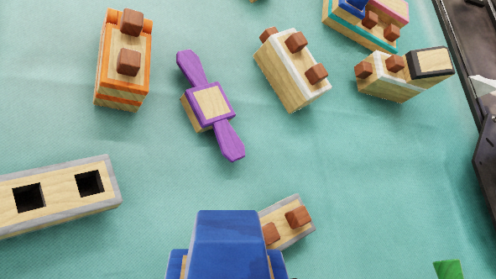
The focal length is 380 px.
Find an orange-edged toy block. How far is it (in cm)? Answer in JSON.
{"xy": [117, 88], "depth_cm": 24.7}
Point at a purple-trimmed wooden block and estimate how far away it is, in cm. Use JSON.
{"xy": [207, 102], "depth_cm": 29.0}
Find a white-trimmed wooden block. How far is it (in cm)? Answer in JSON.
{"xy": [387, 70], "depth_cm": 37.8}
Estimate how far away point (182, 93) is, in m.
0.303
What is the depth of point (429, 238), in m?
0.368
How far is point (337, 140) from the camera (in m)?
0.360
